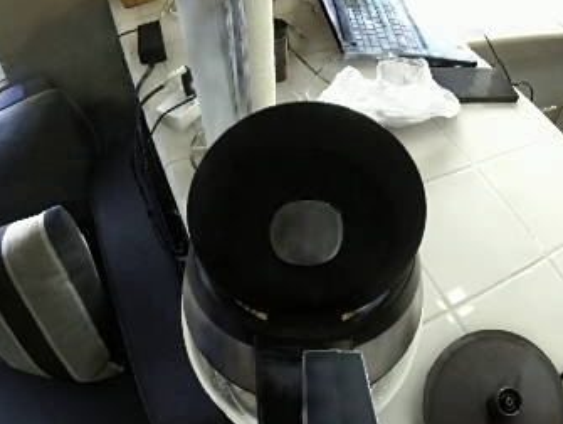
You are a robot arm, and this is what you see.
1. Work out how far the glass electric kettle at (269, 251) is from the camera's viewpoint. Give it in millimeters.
156
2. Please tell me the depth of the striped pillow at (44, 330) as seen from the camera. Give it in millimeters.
679
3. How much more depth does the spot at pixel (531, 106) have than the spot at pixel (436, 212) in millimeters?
123
